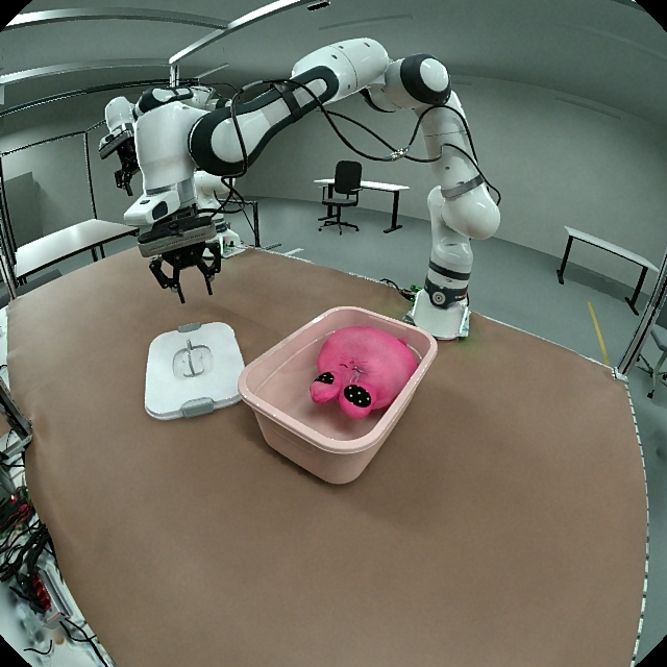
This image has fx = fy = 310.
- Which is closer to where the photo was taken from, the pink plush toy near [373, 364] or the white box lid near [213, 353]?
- the pink plush toy
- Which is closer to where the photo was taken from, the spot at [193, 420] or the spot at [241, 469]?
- the spot at [241, 469]
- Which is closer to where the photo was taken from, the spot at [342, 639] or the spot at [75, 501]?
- the spot at [342, 639]
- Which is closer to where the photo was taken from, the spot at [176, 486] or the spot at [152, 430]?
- the spot at [176, 486]
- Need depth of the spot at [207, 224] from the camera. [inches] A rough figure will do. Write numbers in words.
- sixteen inches
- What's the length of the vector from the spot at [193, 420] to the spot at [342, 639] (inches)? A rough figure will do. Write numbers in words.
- eighteen inches
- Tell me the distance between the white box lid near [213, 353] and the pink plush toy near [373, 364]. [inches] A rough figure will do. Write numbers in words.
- sixteen inches
